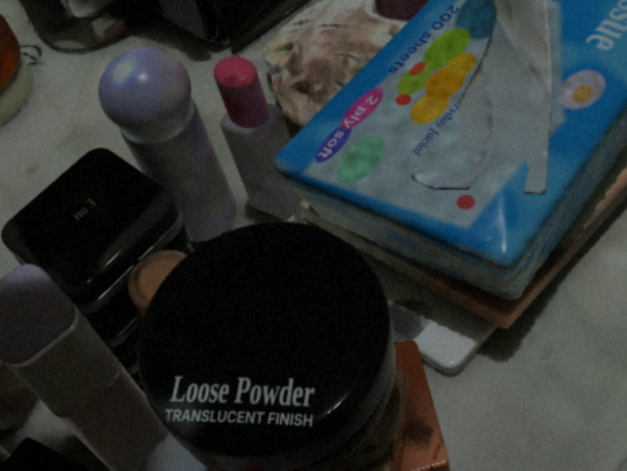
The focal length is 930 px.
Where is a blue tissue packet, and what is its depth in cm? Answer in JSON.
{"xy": [518, 38], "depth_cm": 39.6}
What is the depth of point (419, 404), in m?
0.33
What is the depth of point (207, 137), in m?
0.43
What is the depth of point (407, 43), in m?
0.42
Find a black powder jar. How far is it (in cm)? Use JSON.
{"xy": [214, 347], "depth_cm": 26.2}
